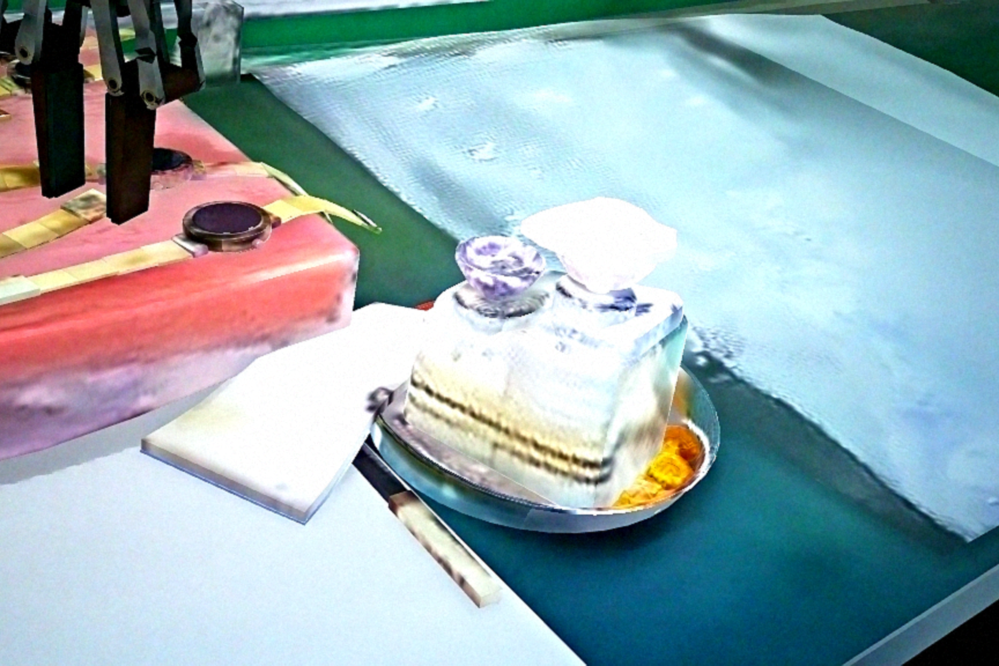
Set the gripper width for the dispenser bottle: how wide is it? In centimetres, please. Roughly is fine. Return JSON.

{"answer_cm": 12}

Please give distance of the dispenser bottle at pixel <509, 384> from the large pink block at pixel <220, 327>. In centimetres, please. Roughly is fine. Return JSON.

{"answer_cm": 13}

